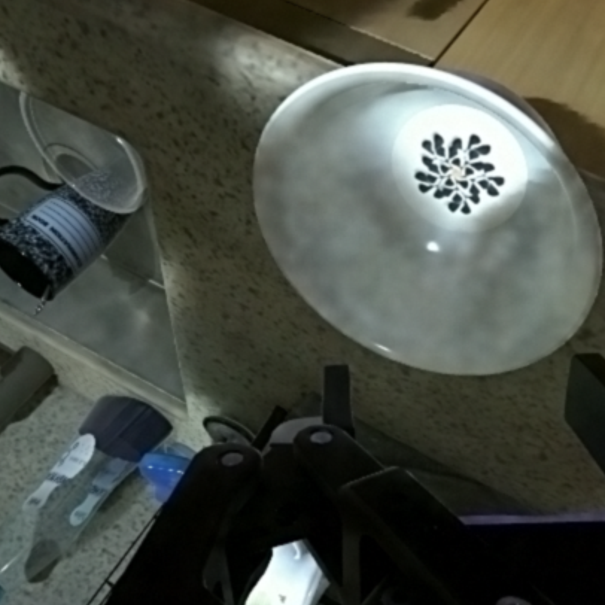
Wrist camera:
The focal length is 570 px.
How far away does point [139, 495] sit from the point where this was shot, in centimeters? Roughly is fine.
approximately 75 centimeters
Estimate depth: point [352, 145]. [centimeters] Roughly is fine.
approximately 28 centimeters
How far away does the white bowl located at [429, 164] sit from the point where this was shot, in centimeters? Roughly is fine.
approximately 28 centimeters
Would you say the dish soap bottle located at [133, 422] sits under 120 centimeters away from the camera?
yes
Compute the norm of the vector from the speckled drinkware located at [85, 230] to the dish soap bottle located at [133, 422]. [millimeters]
approximately 231 millimeters
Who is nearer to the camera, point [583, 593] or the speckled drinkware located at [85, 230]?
point [583, 593]
